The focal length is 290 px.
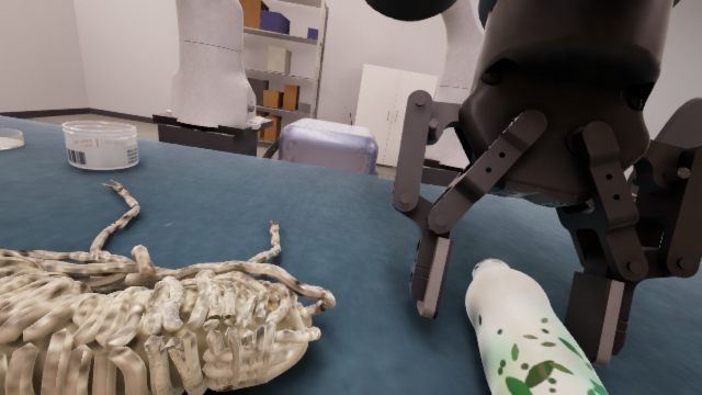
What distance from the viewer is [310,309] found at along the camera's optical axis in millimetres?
137

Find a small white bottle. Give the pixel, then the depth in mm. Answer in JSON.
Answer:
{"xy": [502, 317], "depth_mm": 120}

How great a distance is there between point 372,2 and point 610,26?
19.5 cm

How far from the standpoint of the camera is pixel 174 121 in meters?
0.543

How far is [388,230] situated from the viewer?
0.838 ft

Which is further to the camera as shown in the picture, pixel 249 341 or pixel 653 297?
pixel 653 297

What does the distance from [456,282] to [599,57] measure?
0.465 feet

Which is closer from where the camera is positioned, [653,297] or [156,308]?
[156,308]

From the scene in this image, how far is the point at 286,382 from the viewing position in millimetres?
112

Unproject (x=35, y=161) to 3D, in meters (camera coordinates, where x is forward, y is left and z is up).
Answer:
(0.276, 0.301, 0.034)

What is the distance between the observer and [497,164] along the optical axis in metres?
0.128

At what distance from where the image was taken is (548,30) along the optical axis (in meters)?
0.116

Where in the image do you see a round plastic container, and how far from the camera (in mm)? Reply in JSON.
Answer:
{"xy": [100, 145], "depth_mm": 272}

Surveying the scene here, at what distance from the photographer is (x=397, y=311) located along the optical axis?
0.160 m

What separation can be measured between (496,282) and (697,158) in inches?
3.86

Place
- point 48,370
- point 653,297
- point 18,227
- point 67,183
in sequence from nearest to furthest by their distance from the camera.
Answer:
point 48,370
point 18,227
point 653,297
point 67,183

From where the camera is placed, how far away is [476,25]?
48.8 cm

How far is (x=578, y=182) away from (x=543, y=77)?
5.0 centimetres

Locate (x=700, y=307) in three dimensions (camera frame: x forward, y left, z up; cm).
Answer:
(21.5, -26.0, -8.2)
